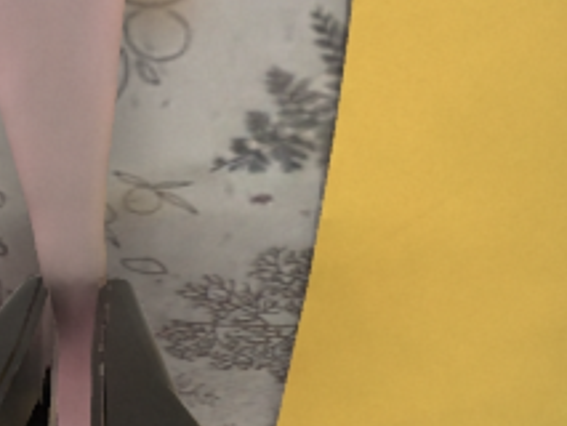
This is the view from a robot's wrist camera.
viewer distance to the yellow napkin seen at [491, 243] (m)	0.135
range offset pixel [445, 336] behind pixel [488, 86] (m)	0.056
sensor-to-pixel [275, 75] distance (m)	0.099
pixel [280, 371] depth estimate (m)	0.160
true distance the yellow napkin seen at [491, 243] to pixel [280, 371] (m)	0.063
sensor-to-pixel [509, 81] distance (m)	0.104
camera-to-pixel [238, 224] distance (m)	0.120
pixel [400, 67] camera depth (m)	0.098
